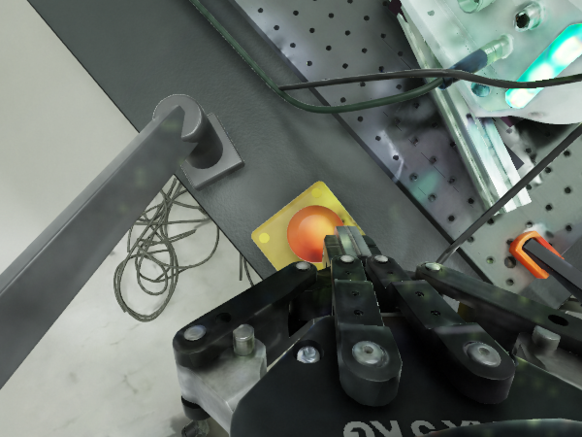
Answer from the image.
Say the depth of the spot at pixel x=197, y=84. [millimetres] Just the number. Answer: 319
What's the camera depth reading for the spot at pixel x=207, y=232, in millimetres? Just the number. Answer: 1052
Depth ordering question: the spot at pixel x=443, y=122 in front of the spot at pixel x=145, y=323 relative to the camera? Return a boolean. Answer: True
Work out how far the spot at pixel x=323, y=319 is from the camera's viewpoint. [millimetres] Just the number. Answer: 92
